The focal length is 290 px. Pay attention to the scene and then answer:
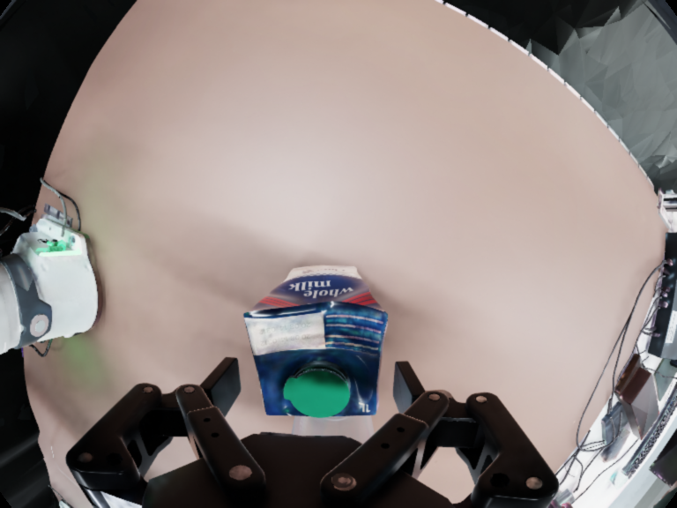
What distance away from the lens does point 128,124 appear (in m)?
0.31

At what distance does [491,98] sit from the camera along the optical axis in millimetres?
315

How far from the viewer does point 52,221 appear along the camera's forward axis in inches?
12.04

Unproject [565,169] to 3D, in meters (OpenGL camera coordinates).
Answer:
(0.343, 0.127, -0.321)

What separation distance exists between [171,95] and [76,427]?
0.69 metres

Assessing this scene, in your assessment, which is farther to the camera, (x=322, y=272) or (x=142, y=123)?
(x=142, y=123)

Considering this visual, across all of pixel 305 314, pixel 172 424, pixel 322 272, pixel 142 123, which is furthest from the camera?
pixel 142 123

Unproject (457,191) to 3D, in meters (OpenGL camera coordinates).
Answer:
(0.145, 0.076, -0.324)

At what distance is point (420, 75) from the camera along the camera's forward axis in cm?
31.3

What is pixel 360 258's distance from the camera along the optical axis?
328 mm

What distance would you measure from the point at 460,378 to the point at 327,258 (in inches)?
9.60

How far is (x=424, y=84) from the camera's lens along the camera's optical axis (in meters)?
0.31

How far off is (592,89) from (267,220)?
24.03 inches

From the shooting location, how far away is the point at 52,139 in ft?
0.99

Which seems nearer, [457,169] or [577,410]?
[457,169]

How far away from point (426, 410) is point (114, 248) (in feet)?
1.42

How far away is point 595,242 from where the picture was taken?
12.95 inches
